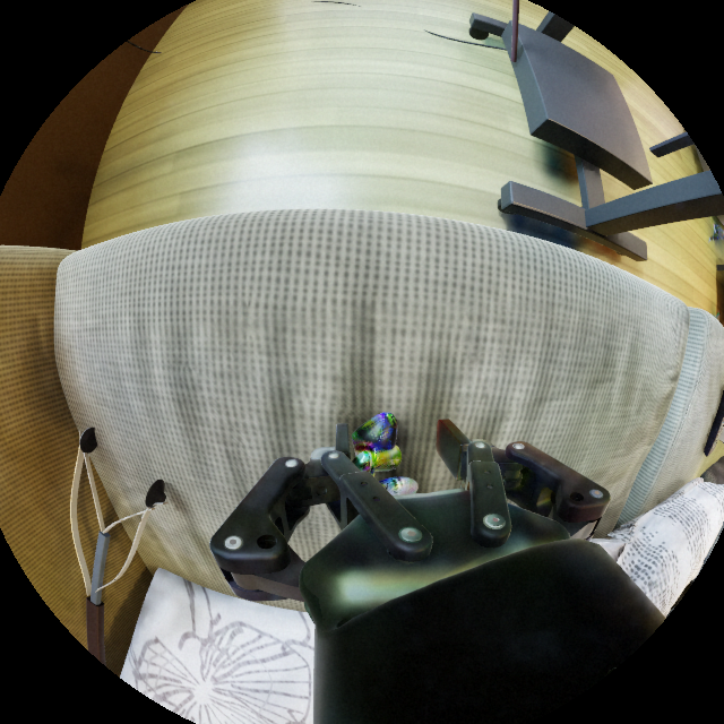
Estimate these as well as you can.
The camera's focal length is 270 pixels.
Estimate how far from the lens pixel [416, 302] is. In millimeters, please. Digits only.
167
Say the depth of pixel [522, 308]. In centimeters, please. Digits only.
16.7
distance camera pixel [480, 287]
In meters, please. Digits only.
0.165
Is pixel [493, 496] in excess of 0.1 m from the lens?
no
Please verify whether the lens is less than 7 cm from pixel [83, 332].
no
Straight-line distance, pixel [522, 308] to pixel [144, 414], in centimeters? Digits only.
31.6
